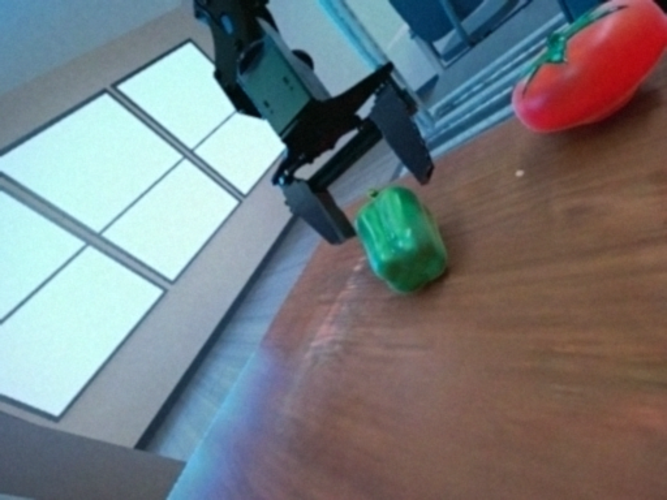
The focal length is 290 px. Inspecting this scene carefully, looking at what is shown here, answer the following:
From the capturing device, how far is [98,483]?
265 millimetres

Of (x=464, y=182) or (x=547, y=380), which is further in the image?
(x=464, y=182)

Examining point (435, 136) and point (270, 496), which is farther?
point (435, 136)

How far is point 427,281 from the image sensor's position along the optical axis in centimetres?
16.7

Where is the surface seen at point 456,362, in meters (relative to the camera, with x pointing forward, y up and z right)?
(0.122, -0.047, 0.051)

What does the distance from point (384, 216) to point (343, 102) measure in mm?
67

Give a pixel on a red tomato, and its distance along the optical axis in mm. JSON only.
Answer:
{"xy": [593, 51], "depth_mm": 119}

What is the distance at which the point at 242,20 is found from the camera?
0.166 m

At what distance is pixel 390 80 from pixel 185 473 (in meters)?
0.317

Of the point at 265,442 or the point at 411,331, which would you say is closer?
the point at 411,331

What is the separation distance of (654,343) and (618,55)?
0.366ft

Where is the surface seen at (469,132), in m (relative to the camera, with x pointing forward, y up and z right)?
(0.365, 0.147, 0.170)

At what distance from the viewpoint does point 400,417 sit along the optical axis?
0.125 m

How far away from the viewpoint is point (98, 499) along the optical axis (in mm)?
241

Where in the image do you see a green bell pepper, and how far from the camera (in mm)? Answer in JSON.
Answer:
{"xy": [409, 242], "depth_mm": 143}

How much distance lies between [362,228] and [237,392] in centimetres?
19.1

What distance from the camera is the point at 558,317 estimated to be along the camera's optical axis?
105 mm

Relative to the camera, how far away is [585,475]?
76 mm

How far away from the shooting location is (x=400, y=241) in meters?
0.145
